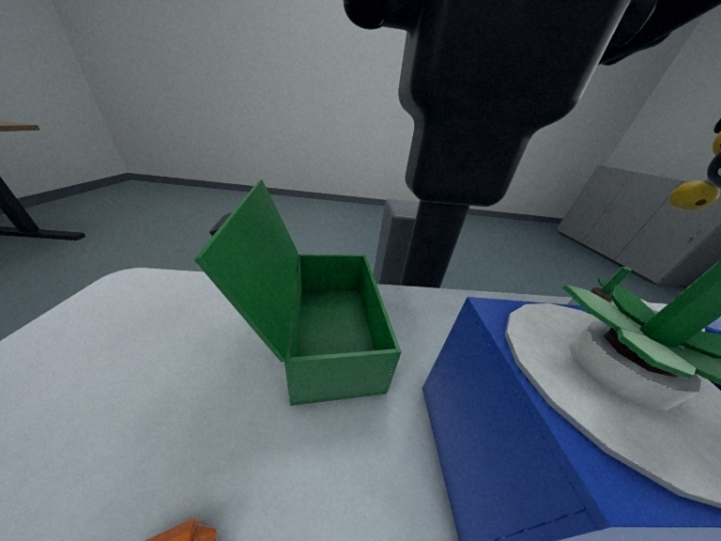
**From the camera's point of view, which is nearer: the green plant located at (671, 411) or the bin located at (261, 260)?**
green plant

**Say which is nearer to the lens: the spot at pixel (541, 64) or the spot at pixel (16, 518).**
spot at pixel (16, 518)

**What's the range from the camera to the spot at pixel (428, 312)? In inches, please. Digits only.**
13.4

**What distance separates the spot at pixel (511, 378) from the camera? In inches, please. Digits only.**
4.7

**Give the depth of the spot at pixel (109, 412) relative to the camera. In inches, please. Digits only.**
7.5

